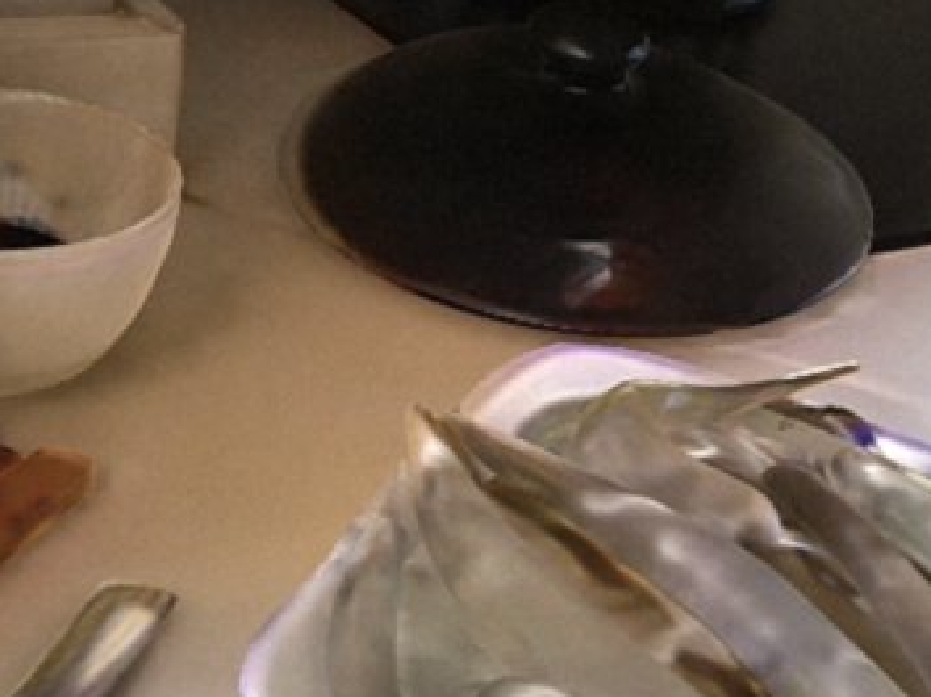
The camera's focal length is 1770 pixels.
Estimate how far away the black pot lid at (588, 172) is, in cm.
58.8
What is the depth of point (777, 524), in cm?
33.9
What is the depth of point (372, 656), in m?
0.300
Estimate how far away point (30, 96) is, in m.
0.469
